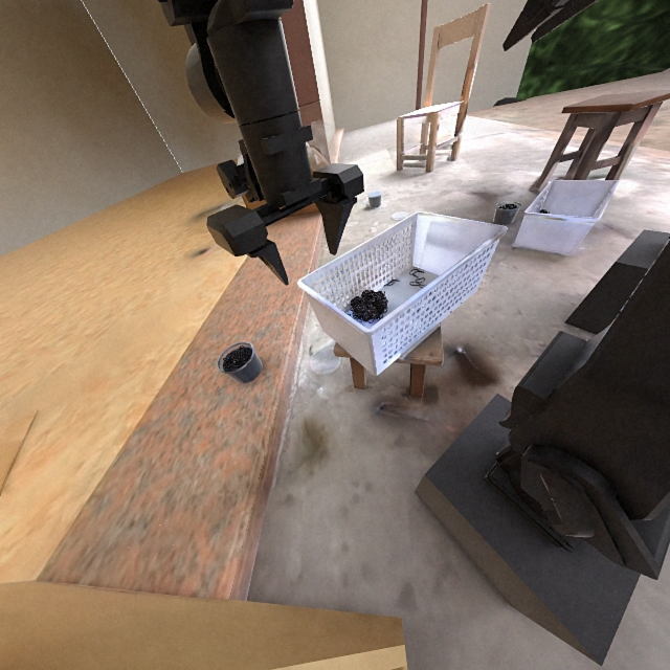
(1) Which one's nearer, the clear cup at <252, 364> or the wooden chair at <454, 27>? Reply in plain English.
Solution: The clear cup, by the look of it.
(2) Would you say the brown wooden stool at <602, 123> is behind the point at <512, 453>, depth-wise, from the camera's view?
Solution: yes
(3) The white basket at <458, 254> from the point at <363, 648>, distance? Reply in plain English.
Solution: Best guess: 48.3cm.
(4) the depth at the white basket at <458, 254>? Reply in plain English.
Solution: 38.7cm or so.
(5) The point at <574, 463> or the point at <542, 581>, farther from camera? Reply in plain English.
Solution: The more distant is the point at <542, 581>.
